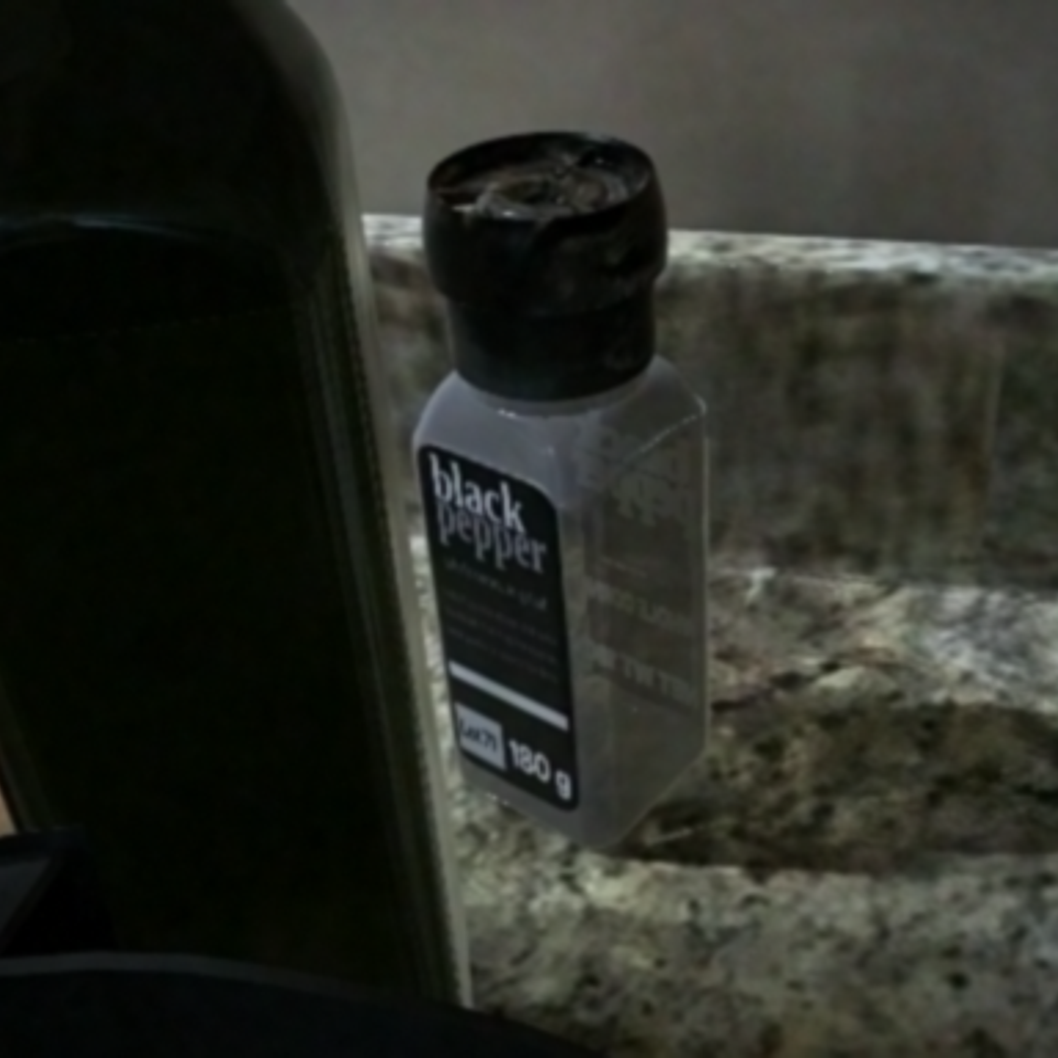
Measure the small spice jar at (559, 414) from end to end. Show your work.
True span ≈ 17.3 cm
Endpoints: (556, 132), (565, 837)
Apparent span = √((565 - 556)² + (837 - 132)²) = 705 px
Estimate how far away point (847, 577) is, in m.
0.48
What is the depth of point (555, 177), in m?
0.33
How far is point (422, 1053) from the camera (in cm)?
17.7
